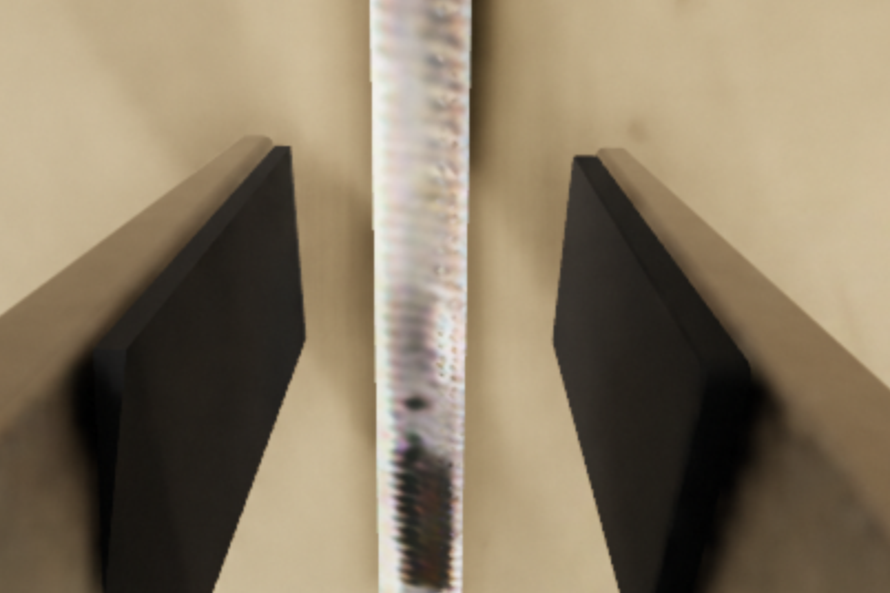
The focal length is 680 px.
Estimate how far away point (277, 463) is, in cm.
11.9
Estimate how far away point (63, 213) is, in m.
0.103
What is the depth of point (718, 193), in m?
0.104
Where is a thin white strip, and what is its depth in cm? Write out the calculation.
Position in the image: (412, 87)
Opposite edges: (374, 190), (467, 190)
Span in pixels = 467 - 374 = 93 px
True span ≈ 1.3 cm
Distance from the camera = focal length × true span / span in pixels = 680 × 1.3 / 93 = 9.5 cm
